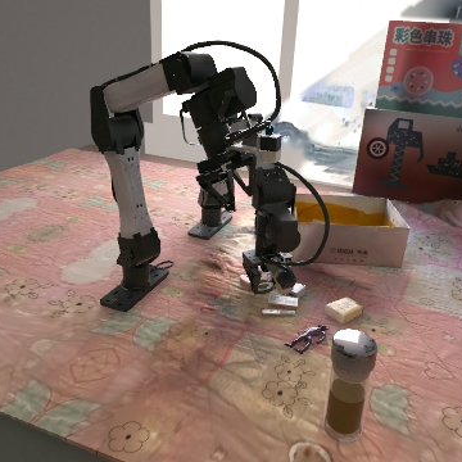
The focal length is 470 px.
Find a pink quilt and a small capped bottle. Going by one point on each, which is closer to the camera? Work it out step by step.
Pink quilt: at (18, 380), depth ~ 83.5 cm
Small capped bottle: at (339, 421), depth ~ 73.0 cm
Depths: 73.0 < 83.5
Answer: small capped bottle
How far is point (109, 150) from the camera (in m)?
0.977
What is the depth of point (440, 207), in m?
1.626
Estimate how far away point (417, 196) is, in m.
1.795
